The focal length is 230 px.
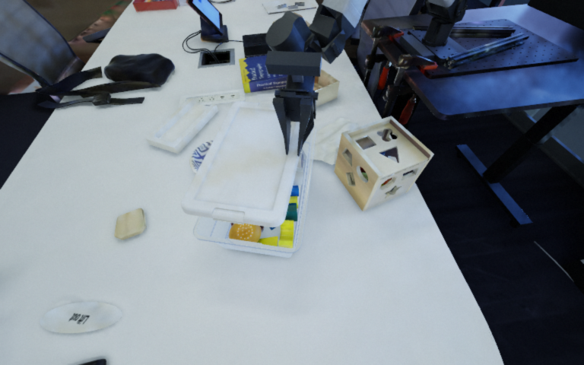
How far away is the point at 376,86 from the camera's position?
1188 mm

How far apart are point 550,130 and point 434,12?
945 mm

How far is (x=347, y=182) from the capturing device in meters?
0.58

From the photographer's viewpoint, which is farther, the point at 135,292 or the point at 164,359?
the point at 135,292

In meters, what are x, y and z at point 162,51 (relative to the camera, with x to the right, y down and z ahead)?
(-0.621, -0.628, 1.091)

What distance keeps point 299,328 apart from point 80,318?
0.42 m

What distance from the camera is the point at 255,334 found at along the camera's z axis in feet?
1.37

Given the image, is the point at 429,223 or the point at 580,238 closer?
the point at 429,223

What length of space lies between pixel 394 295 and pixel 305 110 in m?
0.40

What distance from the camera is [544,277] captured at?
3.795 feet

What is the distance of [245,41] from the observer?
971 millimetres

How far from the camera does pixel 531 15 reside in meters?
0.86

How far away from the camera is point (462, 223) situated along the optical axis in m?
1.34

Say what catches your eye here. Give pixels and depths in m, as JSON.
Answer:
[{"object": "black tablet", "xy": [211, 30], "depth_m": 1.115}, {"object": "black bag", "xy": [139, 68], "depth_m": 0.901}, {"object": "wooden shape sorter cube", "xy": [407, 169], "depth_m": 0.478}, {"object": "small white tray", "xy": [168, 140], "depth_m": 0.712}]

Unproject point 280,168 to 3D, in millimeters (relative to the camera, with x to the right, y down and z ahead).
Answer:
(-23, -29, 477)

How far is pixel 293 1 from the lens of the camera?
4.706 feet

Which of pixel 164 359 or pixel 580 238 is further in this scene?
pixel 580 238

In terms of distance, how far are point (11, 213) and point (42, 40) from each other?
1.15 m
